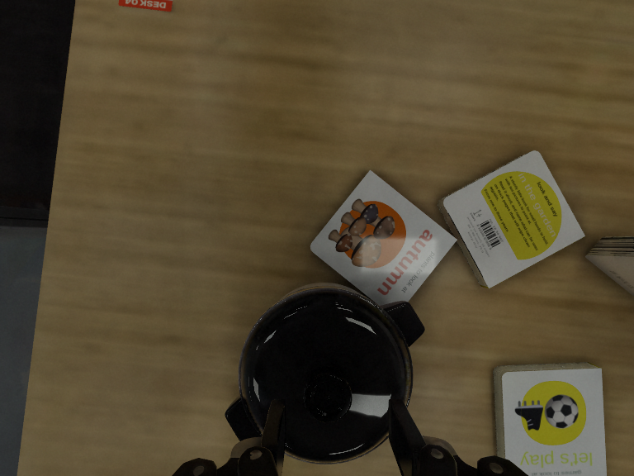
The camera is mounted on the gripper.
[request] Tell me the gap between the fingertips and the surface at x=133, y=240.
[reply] 23.4 centimetres.
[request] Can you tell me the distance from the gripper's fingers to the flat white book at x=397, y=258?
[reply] 14.2 centimetres.
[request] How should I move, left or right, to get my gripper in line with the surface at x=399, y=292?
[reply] Right.
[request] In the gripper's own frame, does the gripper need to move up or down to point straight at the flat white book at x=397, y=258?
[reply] Up.
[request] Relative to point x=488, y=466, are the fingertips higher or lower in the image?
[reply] Higher.
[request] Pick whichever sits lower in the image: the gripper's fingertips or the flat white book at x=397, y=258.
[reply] The gripper's fingertips.
